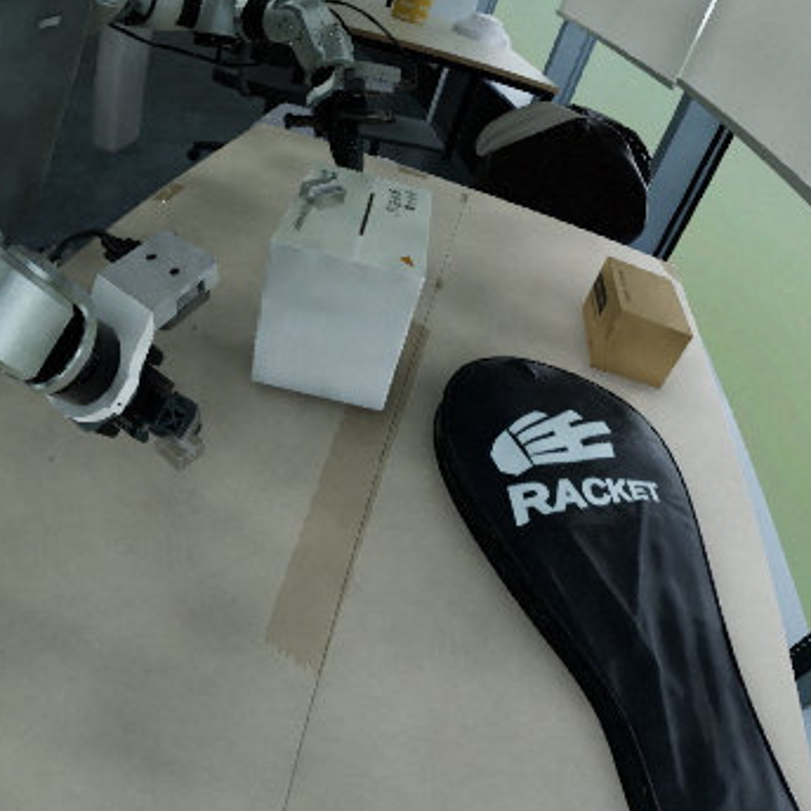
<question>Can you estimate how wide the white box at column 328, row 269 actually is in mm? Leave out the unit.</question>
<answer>120</answer>
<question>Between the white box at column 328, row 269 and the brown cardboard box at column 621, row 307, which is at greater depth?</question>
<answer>brown cardboard box</answer>
